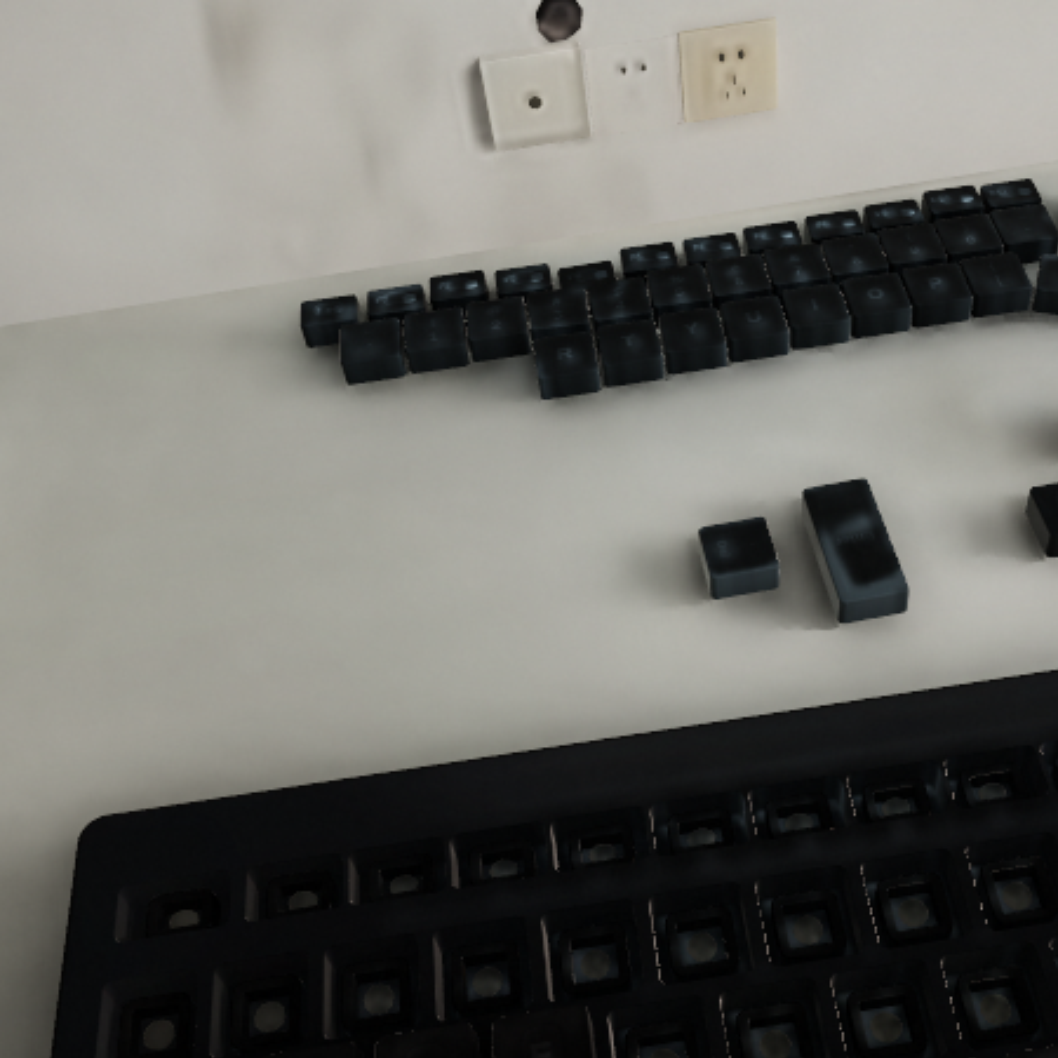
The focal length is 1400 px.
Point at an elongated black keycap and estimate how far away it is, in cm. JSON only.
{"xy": [861, 581], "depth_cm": 30.5}
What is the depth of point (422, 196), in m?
1.27
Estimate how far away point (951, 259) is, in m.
0.38
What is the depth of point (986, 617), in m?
0.31
